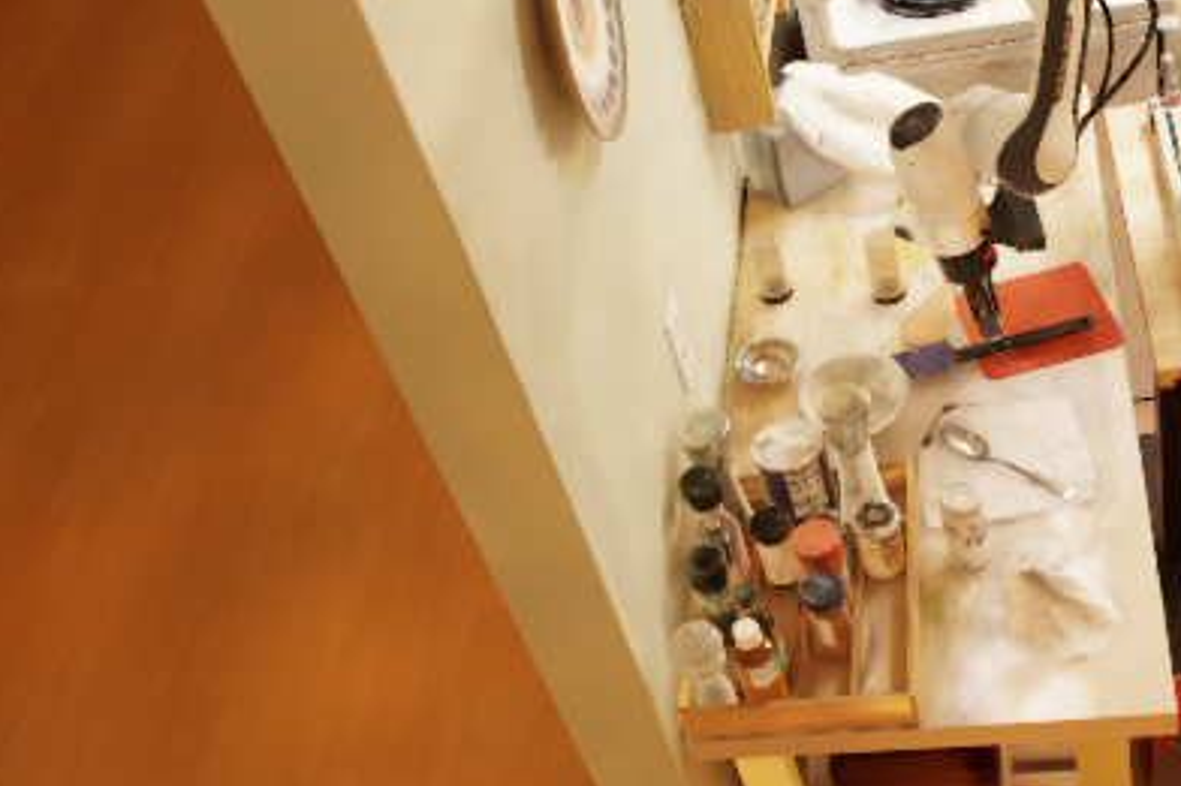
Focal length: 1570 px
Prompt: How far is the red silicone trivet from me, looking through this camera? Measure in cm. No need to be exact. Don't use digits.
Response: two hundred twelve centimetres

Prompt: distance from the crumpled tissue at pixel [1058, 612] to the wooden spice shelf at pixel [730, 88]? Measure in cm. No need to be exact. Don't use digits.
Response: ninety-one centimetres

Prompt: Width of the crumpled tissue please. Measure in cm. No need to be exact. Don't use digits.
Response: thirteen centimetres

